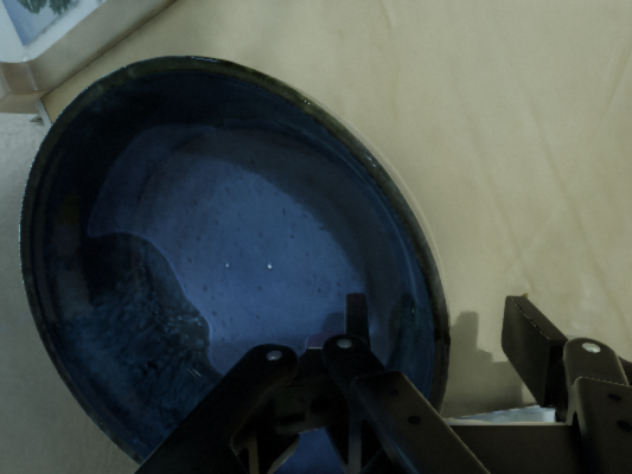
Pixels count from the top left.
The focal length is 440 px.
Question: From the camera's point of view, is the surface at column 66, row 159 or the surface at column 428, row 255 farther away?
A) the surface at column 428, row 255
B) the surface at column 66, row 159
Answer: B) the surface at column 66, row 159

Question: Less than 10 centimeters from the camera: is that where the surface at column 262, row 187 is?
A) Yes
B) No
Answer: B) No

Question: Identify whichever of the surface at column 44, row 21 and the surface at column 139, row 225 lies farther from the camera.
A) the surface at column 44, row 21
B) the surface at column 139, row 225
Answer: A) the surface at column 44, row 21

